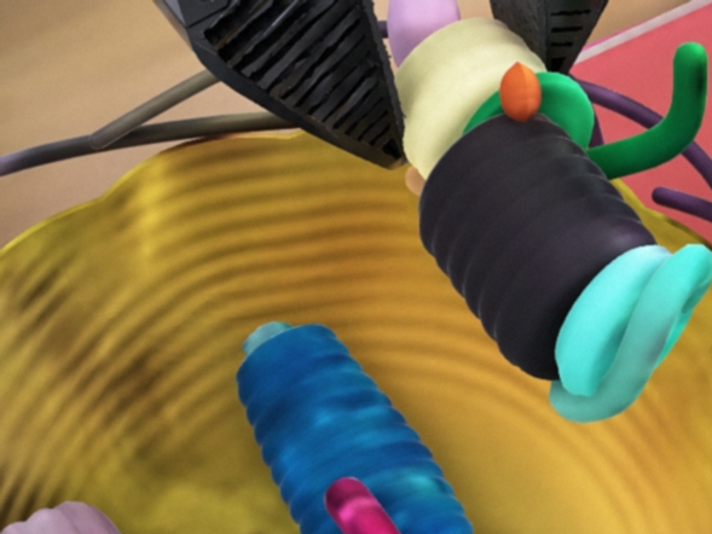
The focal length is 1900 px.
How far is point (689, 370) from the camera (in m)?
0.377
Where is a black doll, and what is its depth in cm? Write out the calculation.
Location: (502, 207)
Endpoints: (548, 72), (562, 416)
Apparent span = √((562 - 548)² + (416 - 72)²) = 344 px
True span ≈ 5.3 cm
Distance from the camera = focal length × true span / apparent span = 1900 × 5.3 / 344 = 29.3 cm
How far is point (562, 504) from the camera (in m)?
0.393
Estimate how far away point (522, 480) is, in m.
0.395
